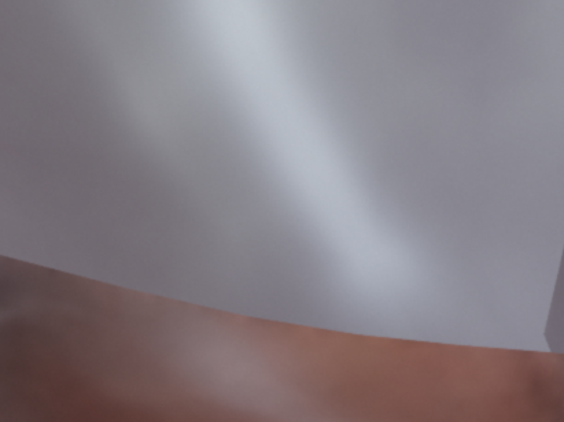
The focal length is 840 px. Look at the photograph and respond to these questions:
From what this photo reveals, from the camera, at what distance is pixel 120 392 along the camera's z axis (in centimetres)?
6.2

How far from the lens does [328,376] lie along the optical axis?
67 millimetres

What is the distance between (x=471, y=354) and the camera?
0.071 meters

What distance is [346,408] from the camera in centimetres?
6.7

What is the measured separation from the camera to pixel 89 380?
6.2cm

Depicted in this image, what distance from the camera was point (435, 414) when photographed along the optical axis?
7.0cm

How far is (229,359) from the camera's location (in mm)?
64

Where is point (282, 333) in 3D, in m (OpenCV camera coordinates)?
(0.000, 0.010, 0.066)

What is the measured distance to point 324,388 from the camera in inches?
2.63

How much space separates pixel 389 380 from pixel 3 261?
0.104 ft

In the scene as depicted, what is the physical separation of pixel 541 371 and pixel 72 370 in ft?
0.131

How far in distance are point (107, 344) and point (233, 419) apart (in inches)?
0.46

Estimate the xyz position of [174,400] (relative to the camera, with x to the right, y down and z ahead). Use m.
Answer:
(-0.008, 0.014, 0.063)

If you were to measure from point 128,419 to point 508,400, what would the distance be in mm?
32

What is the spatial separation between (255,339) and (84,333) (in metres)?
0.013

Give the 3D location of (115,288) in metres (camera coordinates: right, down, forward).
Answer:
(-0.012, 0.006, 0.062)

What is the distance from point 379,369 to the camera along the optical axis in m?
0.068
